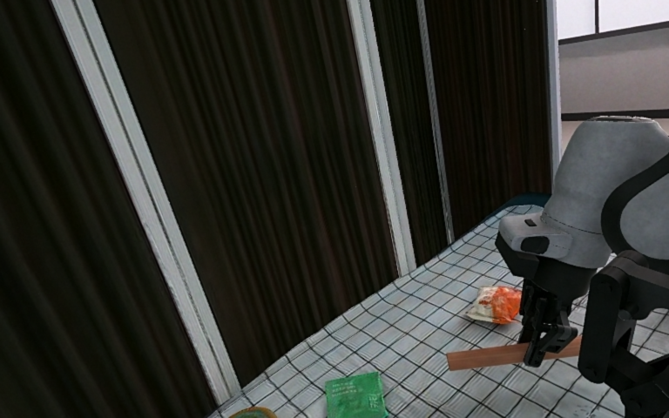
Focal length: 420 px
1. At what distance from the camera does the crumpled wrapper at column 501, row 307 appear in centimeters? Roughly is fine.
75 cm
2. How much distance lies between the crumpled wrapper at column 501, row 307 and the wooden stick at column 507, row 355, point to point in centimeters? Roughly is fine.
15 cm
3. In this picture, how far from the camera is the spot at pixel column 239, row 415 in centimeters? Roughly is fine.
62 cm
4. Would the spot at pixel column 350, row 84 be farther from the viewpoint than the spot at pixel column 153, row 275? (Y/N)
Y
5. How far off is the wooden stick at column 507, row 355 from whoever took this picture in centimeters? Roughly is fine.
60 cm
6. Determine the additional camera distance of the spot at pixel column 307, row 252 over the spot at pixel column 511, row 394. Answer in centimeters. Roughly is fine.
26 cm
